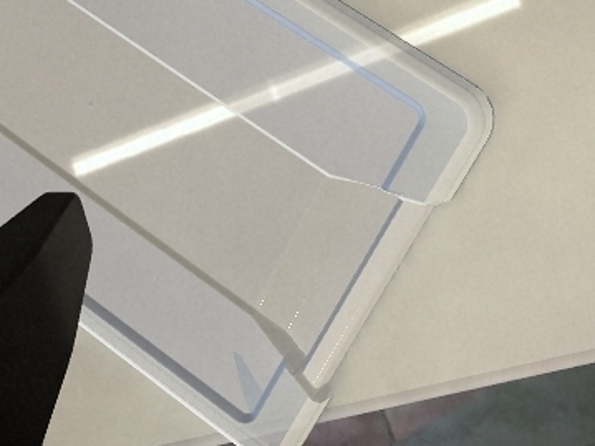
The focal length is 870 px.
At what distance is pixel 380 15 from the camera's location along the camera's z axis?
29.2 cm

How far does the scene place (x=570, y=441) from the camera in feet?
3.910

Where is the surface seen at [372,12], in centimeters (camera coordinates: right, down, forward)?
(2.6, -7.2, 29.3)

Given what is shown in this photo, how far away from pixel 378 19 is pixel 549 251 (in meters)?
0.098

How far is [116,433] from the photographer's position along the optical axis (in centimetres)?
38.2

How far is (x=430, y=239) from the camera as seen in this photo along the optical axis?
30.1 centimetres

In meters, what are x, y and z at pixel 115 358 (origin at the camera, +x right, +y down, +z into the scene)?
(-0.075, 0.056, 0.373)

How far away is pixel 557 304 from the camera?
0.939 feet

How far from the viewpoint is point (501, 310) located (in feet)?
0.969

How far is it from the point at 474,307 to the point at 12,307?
8.68 inches

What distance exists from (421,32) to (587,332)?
11.5 centimetres

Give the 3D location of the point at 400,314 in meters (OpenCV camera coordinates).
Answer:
(0.037, 0.033, 0.312)

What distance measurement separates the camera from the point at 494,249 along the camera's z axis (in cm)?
29.2

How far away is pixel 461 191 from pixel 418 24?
0.192 ft

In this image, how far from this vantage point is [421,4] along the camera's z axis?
285 mm

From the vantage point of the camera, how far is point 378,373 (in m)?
0.321
